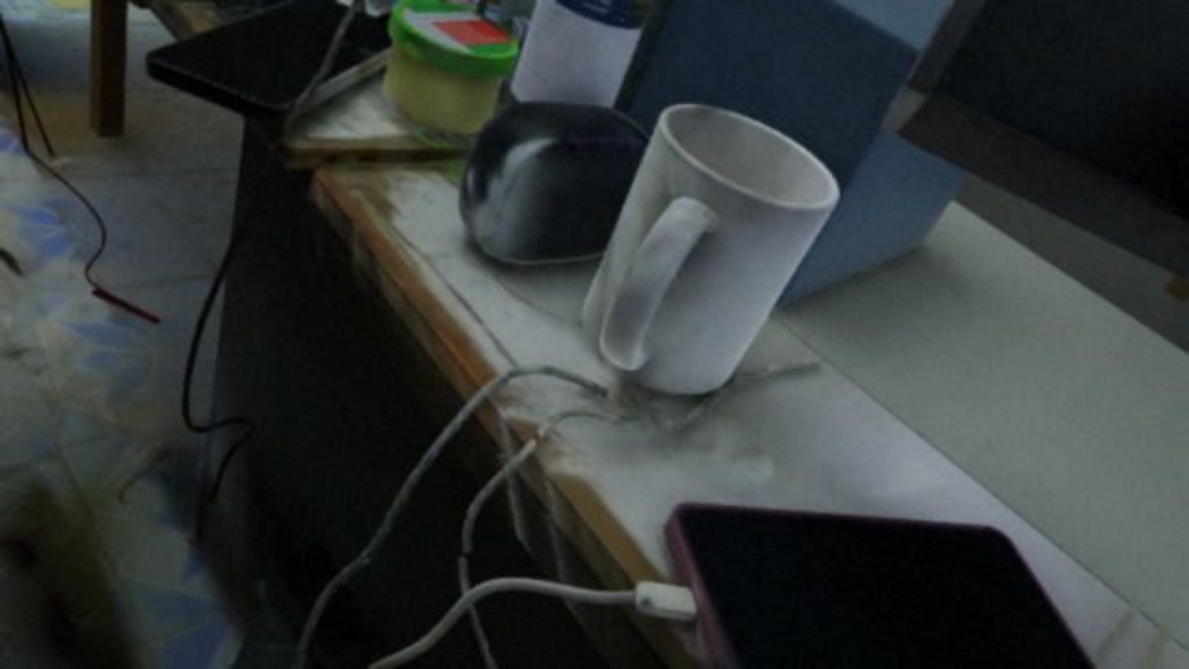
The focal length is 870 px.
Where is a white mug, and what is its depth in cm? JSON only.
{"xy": [649, 303], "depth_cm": 31.3}
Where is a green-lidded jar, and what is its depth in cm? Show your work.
Pixel: (422, 97)
Edges: (384, 77), (493, 111)
Size in the image = sqrt((493 - 384)**2 + (111 - 77)**2) = 114 px
Physical size ~ 6.2 cm
Depth = focal length * physical size / size in the image = 870 * 6.2 / 114 = 47.3 cm
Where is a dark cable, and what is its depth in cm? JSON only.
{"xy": [268, 160], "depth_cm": 42.2}
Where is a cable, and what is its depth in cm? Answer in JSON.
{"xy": [355, 569], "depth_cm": 35.8}
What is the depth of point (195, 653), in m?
0.936
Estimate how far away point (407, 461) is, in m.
0.623
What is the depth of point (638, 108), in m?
0.505
